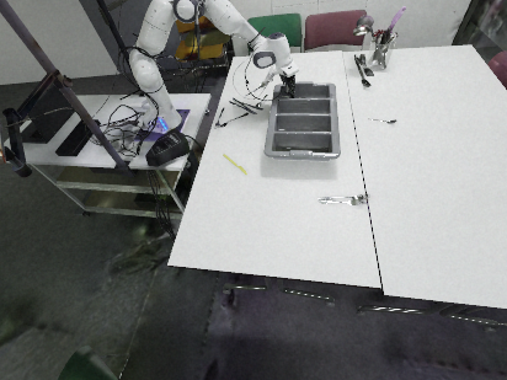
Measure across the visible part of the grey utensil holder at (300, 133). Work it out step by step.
True size ≈ 32.3 cm
Edges: (268, 119), (338, 122)
Size in pixels = √((338 - 268)² + (122 - 119)²) = 70 px
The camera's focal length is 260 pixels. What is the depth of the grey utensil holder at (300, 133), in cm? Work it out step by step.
Depth = focal length × true size / size in pixels = 260 × 32.3 / 70 = 120.0 cm
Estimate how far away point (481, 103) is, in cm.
127.8
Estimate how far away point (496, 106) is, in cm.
125.5
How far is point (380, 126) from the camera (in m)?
1.278
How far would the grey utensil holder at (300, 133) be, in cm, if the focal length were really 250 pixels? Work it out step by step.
Depth = focal length × true size / size in pixels = 250 × 32.3 / 70 = 115.4 cm
